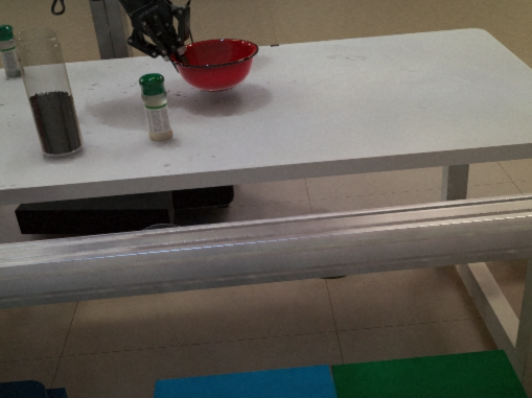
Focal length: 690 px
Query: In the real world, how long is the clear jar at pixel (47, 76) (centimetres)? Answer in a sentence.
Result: Tip to tip, the clear jar at pixel (47, 76) measures about 19.2cm.
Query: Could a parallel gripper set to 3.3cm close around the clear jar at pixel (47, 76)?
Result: no
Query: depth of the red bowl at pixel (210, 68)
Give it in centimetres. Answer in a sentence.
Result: In this image, the depth of the red bowl at pixel (210, 68) is roughly 115.2cm.
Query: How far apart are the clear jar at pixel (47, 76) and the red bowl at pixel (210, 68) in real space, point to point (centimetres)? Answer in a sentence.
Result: The distance separating the clear jar at pixel (47, 76) and the red bowl at pixel (210, 68) is roughly 27.2cm.
